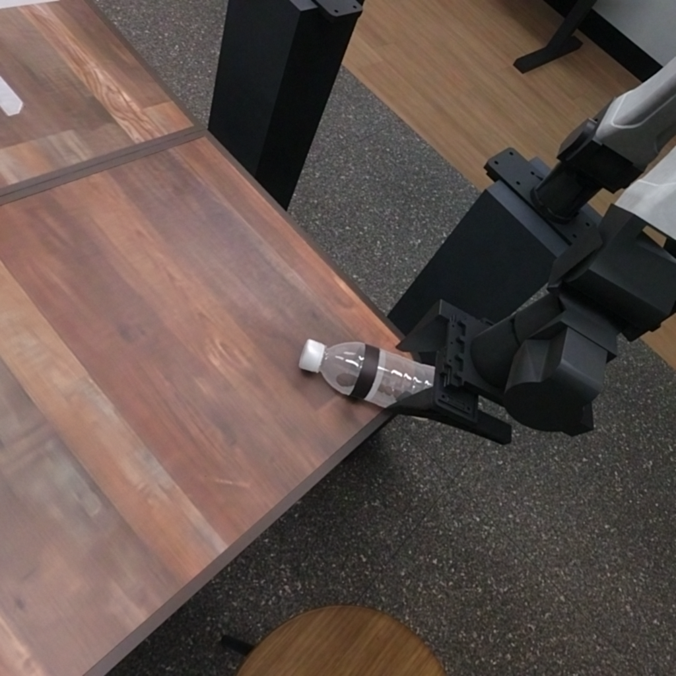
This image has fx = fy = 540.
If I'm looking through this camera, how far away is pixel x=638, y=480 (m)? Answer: Approximately 1.618 metres.
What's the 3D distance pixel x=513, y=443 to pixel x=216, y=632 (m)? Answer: Approximately 0.917 metres.
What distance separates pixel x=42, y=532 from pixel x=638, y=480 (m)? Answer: It's about 1.651 metres.
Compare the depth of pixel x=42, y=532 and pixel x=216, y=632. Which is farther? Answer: The more distant is pixel x=216, y=632.
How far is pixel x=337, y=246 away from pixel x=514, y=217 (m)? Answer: My estimate is 1.029 metres.
